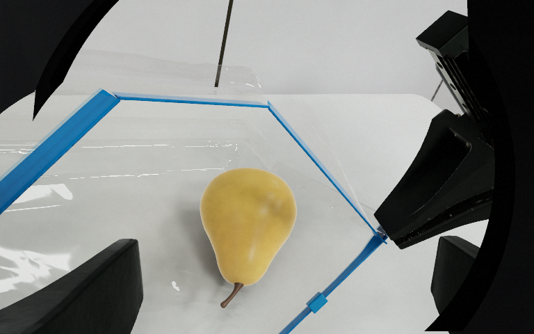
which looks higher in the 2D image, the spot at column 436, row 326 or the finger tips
In the 2D image, the finger tips appear higher than the spot at column 436, row 326.
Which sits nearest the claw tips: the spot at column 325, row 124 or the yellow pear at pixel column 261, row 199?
The answer is the yellow pear at pixel column 261, row 199.
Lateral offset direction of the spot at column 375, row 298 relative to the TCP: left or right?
Pretty sure it's right.
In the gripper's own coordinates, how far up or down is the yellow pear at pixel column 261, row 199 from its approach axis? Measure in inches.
Move 1.9 inches down.
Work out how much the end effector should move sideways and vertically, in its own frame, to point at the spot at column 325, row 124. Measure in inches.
Shift 2.7 inches to the right and 2.3 inches down.
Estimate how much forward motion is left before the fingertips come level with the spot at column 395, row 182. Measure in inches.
12.9 inches ahead.
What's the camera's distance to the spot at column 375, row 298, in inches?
Approximately 13.3 inches.
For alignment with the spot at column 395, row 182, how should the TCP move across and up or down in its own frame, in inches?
The in-plane displacement from the gripper axis to the spot at column 395, row 182 amounts to 5.6 inches to the right and 4.1 inches down.
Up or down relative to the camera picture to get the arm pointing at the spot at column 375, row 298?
Shift down.
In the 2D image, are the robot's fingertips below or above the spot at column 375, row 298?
The robot's fingertips appear above the spot at column 375, row 298 in the 2D image.
